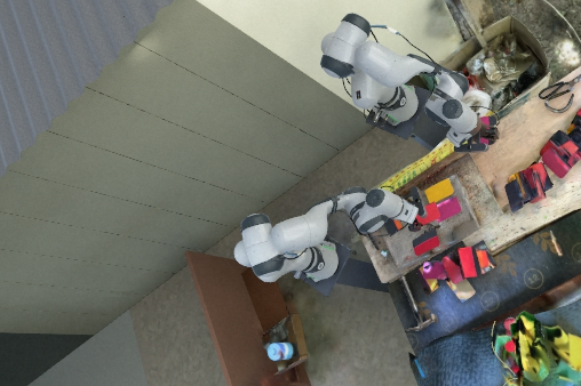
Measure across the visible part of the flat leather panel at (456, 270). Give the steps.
Real size ≈ 11.3 cm
Endpoints: (448, 254), (461, 280)
Size in pixels = √((461 − 448)² + (280 − 254)²) = 29 px
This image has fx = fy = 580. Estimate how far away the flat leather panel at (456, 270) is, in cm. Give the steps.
Distance = focal length × real size / size in pixels = 580 × 11.3 / 29 = 226.0 cm
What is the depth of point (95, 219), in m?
3.23
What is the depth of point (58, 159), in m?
2.73
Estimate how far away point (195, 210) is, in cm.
354.8
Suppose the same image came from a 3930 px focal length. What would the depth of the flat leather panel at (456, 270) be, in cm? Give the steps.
Distance = focal length × real size / size in pixels = 3930 × 11.3 / 29 = 1531.3 cm
